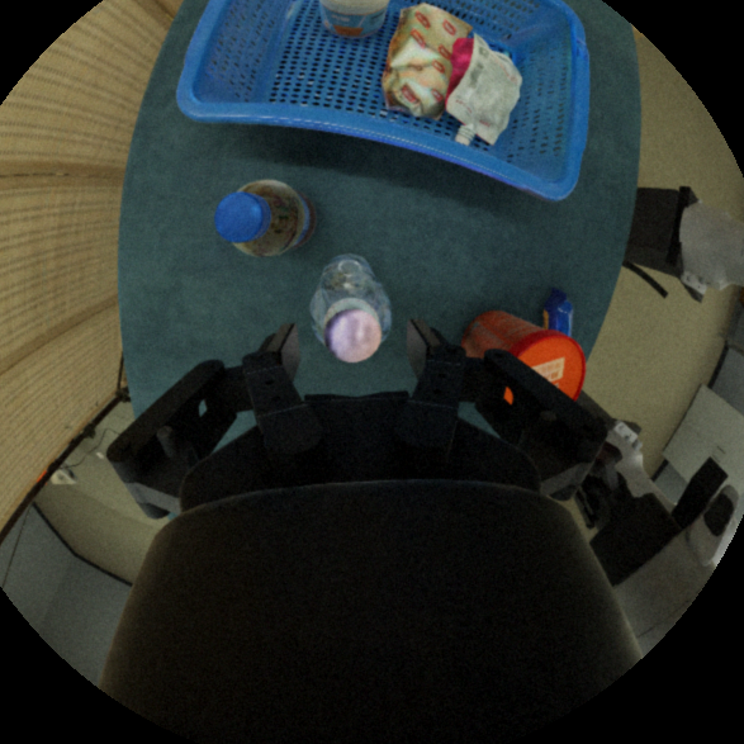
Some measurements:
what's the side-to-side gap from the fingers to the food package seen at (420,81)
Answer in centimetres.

right by 6.9 centimetres

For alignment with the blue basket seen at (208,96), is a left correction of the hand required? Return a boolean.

true

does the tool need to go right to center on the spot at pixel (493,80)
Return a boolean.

true

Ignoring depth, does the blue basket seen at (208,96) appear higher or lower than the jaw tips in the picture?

higher

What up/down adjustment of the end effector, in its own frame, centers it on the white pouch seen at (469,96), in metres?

up by 0.202 metres

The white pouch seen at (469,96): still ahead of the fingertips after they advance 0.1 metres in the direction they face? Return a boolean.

true

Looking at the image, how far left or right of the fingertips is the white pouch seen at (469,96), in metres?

right by 0.118 metres

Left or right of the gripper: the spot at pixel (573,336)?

right

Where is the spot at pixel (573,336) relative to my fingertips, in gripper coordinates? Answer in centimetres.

right by 33.6 centimetres, down by 7.1 centimetres and forward by 18.5 centimetres

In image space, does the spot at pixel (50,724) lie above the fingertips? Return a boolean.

false

